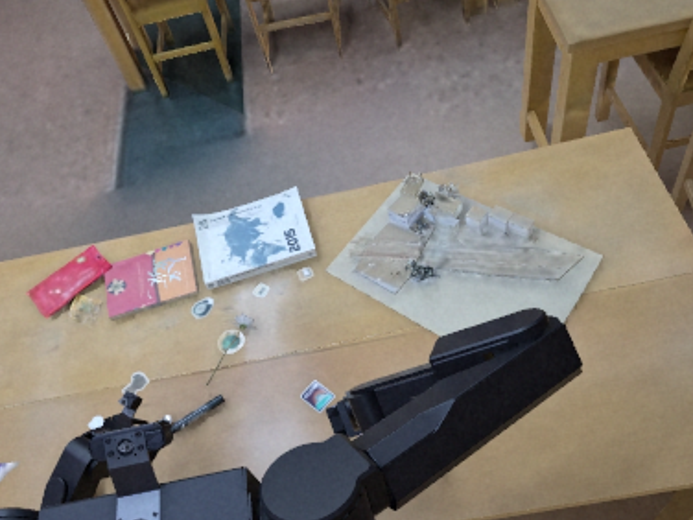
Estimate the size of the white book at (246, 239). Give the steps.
Physical size ~ 27.8 cm
Edges: (199, 252), (307, 223)
Size in the image = sqrt((307 - 199)**2 + (252 - 223)**2) = 112 px
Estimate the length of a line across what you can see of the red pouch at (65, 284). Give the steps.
Physical size ~ 20.4 cm
Edges: (36, 306), (102, 256)
Size in the image = sqrt((102 - 36)**2 + (306 - 256)**2) = 83 px
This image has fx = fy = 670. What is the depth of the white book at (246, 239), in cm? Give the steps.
Distance from the camera = focal length * physical size / size in the image = 670 * 27.8 / 112 = 166.3 cm
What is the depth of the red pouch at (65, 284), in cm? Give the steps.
Distance from the camera = focal length * physical size / size in the image = 670 * 20.4 / 83 = 164.7 cm
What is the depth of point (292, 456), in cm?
80.7
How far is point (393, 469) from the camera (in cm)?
78.8
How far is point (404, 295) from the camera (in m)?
1.504
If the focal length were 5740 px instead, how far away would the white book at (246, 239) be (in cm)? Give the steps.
Distance from the camera = focal length * physical size / size in the image = 5740 * 27.8 / 112 = 1424.8 cm
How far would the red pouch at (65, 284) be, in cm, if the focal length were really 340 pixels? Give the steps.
Distance from the camera = focal length * physical size / size in the image = 340 * 20.4 / 83 = 83.6 cm
